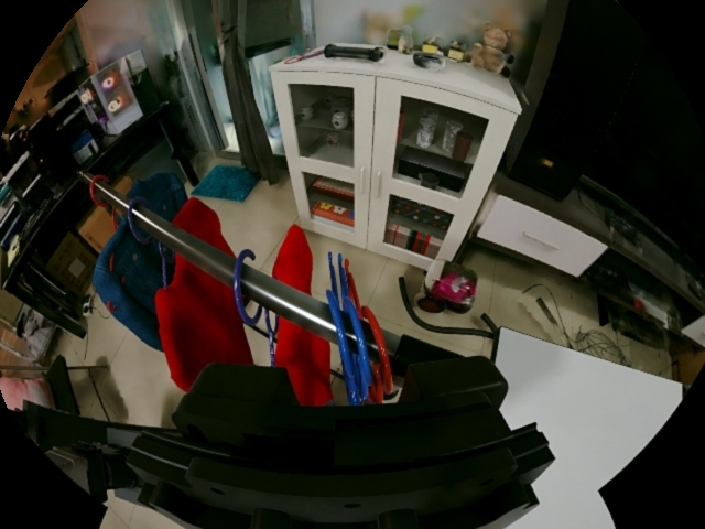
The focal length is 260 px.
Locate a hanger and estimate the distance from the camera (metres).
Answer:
[348,368], 0.154 metres

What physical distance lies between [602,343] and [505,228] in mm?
1145

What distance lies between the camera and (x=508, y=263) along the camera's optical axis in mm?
1324

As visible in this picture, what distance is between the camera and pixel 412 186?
2.960ft

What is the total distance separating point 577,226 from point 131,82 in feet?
7.585

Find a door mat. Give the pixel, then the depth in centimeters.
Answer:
(240, 186), 165.8 centimeters

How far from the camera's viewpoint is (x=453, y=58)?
0.749 metres

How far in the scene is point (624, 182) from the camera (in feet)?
1.817

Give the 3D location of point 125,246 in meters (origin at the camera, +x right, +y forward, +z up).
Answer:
(-0.457, 0.375, 0.037)

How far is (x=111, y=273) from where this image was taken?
332 millimetres

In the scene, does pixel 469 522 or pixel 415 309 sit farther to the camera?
pixel 415 309

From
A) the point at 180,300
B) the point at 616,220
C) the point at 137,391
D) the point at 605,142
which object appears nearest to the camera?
the point at 180,300

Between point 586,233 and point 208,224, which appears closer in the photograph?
point 208,224

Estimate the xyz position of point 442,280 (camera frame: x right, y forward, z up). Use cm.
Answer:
(36.7, 100.9, -6.5)

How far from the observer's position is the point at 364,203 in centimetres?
107.7

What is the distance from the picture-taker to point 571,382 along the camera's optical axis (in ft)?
0.982

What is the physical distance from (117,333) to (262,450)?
1.790m

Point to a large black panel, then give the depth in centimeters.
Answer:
(564,83), 40.2 centimeters

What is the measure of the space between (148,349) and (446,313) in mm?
1585

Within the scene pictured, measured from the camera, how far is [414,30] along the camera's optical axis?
771 mm
